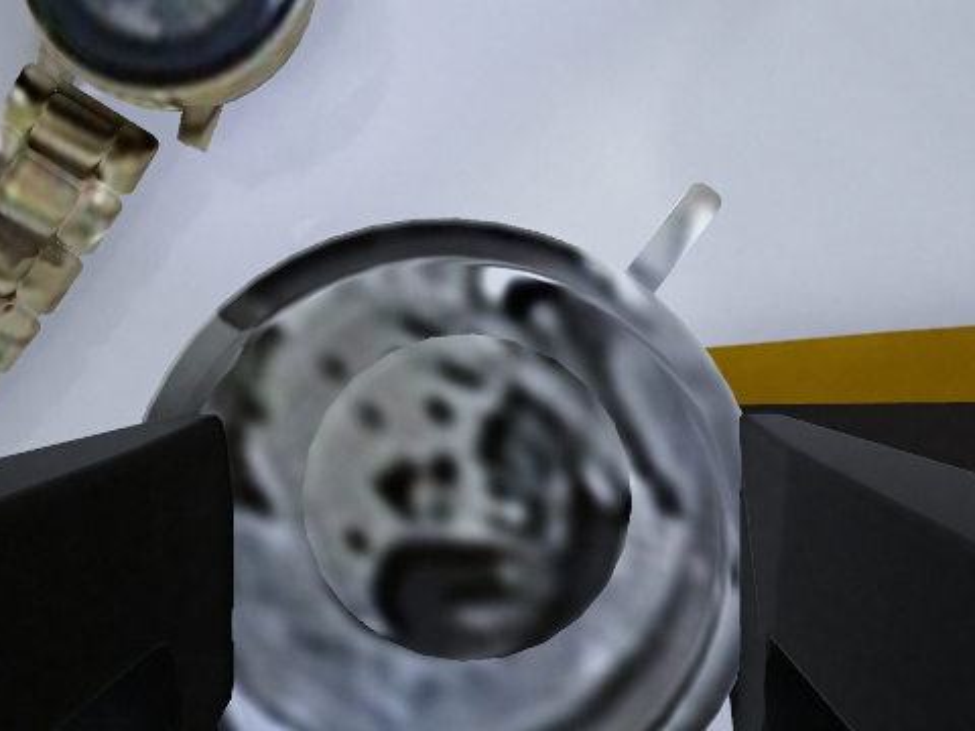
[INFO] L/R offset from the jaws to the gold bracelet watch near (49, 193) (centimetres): left by 5
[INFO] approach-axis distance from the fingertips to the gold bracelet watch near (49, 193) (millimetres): 75
